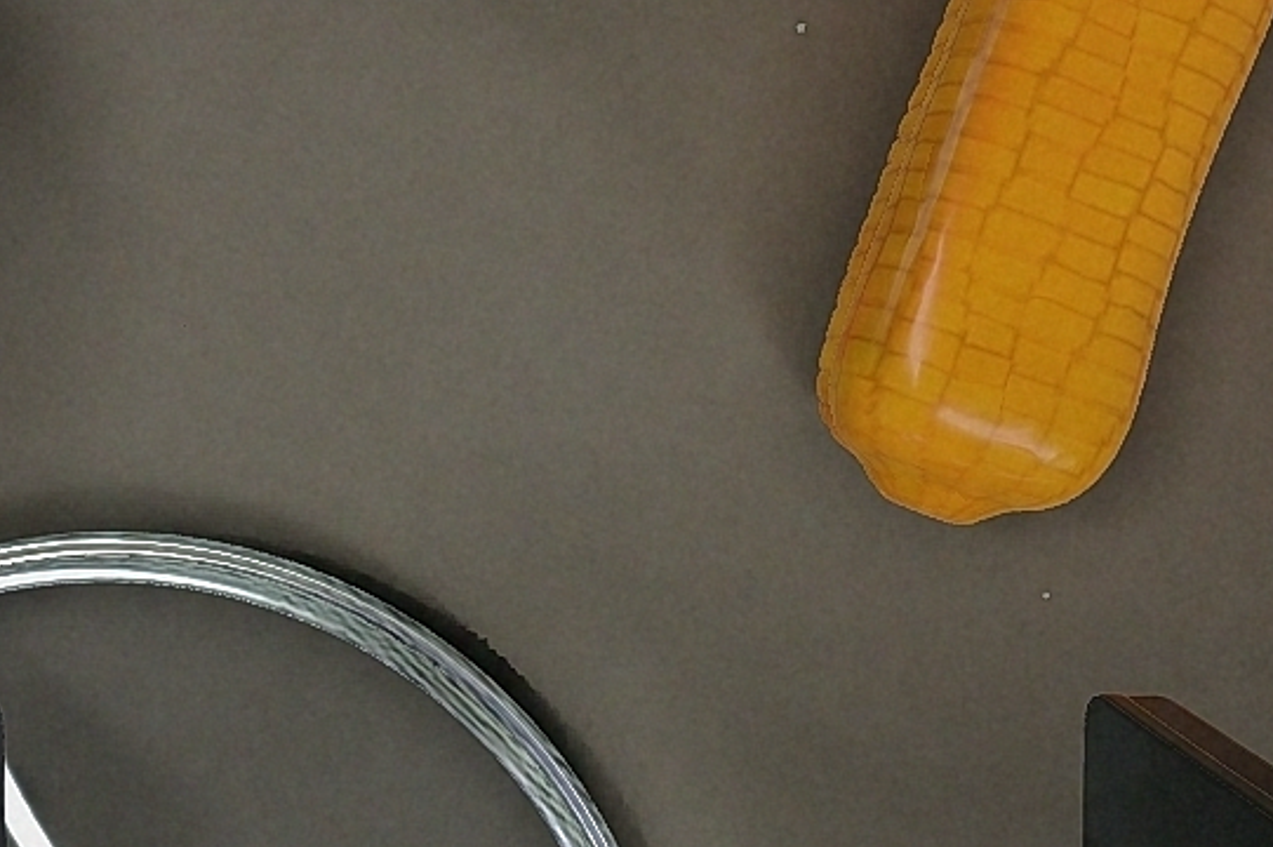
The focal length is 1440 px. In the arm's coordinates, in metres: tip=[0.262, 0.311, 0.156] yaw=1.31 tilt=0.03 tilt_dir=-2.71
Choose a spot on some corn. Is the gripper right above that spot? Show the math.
Corn: pixel (1034, 318)
Spot straight below the gripper: (539, 553)
Gap right in the image ≈ 0.066 m
Gap up in the image ≈ 0.037 m
Image right, in the arm's axes = (cos(yaw), sin(yaw)) = (cos(1.31), sin(1.31)) = (0.258, 0.966)
Image up, in the arm's axes = (-sin(yaw), cos(yaw)) = (-0.966, 0.258)
Move = gap right · image right + gap up · image up = 0.066 · (0.258, 0.966) + 0.037 · (-0.966, 0.258) = (-0.019, 0.073) m
Target = tip + move = (0.262, 0.311) + (-0.019, 0.073) = (0.243, 0.384) m
Length of the move = √((-0.019)² + 0.073²) = 0.075 m
Lined up (within 0.02 m)? 0.075 ≥ 0.02, so no
